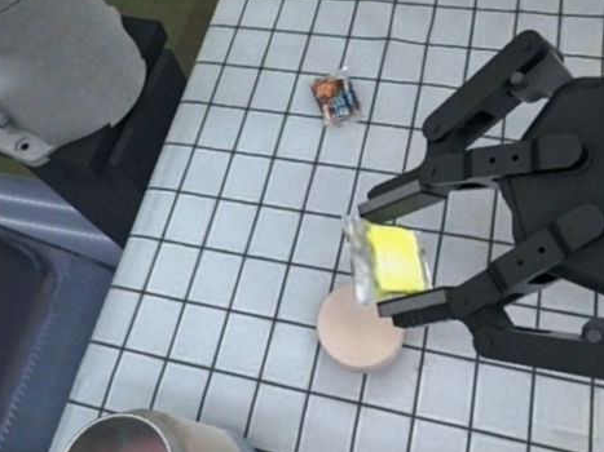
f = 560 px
**Question:** Measure the straight-line distance from the dark brown wrapped candy located at (x=342, y=97) to the yellow wrapped candy located at (x=371, y=269). I need it in mm.
**Answer:** 280

**Question:** Given the yellow wrapped candy located at (x=371, y=269) and the dark brown wrapped candy located at (x=342, y=97), return the one closer to the camera.
**Answer:** yellow wrapped candy

**Question:** What's the as-the-crow-flies distance from pixel (x=326, y=82) to pixel (x=424, y=329) in mm?
**Answer:** 242

